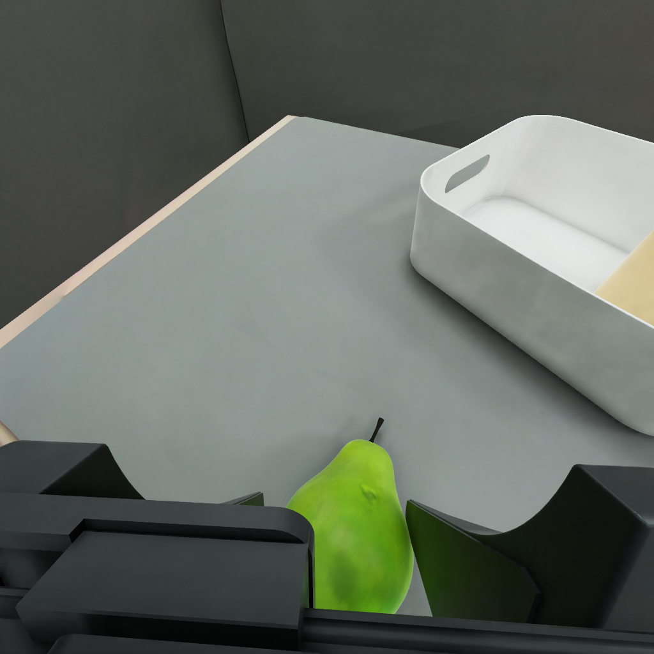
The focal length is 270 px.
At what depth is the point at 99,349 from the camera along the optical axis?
0.828 ft

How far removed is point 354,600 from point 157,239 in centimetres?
38.7

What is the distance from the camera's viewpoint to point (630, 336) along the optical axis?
155mm

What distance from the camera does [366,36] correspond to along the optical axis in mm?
399

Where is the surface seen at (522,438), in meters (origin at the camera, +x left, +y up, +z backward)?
(-0.145, -0.083, -0.197)

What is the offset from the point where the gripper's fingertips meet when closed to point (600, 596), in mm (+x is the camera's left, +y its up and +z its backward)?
(-38, 51, 98)

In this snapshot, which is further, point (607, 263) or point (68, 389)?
point (607, 263)

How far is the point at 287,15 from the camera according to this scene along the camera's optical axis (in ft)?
1.402

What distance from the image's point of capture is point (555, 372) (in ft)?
0.715

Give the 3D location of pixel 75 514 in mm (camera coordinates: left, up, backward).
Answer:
(33, -24, -35)

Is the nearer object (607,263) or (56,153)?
(607,263)

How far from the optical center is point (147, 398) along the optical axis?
22.5 cm

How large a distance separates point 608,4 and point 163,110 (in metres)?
0.624

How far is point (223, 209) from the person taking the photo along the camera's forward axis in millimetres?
359

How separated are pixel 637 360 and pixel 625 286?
94 millimetres

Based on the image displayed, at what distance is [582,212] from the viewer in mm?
297

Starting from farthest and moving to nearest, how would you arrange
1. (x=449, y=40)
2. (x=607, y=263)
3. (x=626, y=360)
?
(x=449, y=40), (x=607, y=263), (x=626, y=360)

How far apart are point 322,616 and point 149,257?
0.373 metres

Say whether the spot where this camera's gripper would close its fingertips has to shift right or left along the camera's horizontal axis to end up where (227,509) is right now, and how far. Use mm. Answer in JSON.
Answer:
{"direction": "left", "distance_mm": 17}

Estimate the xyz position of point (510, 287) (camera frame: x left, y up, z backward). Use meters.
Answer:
(-0.138, 0.030, -0.199)

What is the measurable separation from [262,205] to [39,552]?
15.01 inches

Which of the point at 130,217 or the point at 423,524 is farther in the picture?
the point at 130,217

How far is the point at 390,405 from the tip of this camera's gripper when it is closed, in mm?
93

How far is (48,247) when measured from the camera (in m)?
0.403

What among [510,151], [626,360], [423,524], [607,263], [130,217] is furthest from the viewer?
[130,217]

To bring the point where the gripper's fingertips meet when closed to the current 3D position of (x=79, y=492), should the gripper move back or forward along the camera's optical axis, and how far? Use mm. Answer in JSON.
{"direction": "back", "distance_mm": 94}

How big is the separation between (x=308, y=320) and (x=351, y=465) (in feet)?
0.466
